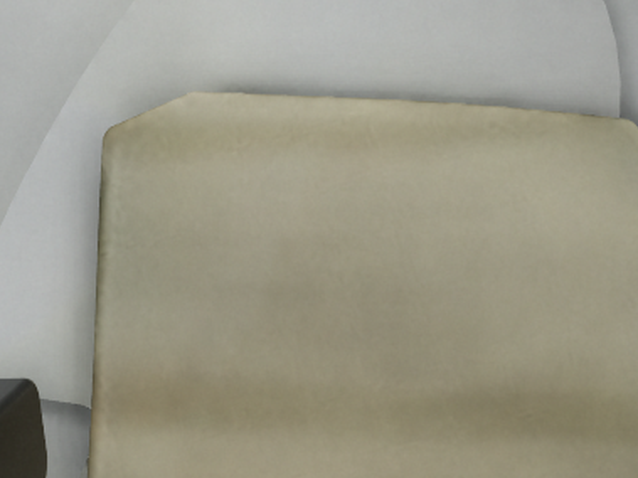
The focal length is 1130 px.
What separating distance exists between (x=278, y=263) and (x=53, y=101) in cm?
3.6

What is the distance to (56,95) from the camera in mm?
141

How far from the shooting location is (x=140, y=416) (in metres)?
0.128

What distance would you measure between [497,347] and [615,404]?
15 millimetres

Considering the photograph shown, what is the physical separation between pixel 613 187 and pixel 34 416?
0.067 metres

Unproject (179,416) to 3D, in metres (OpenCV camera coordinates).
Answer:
(-0.016, 0.020, 0.128)

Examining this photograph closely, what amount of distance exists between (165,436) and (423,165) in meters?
0.042

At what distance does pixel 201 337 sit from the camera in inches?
5.07

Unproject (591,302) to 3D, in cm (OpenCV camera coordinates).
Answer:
(3.1, 0.7, 12.6)

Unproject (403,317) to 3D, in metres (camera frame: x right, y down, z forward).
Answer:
(0.010, 0.009, 0.128)

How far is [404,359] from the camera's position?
127mm

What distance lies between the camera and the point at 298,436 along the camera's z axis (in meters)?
0.127

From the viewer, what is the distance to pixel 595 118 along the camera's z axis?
0.128 m

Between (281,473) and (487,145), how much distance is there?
0.044 metres

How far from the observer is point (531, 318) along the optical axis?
127mm

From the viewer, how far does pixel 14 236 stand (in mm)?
137

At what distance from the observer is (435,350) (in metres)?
0.127
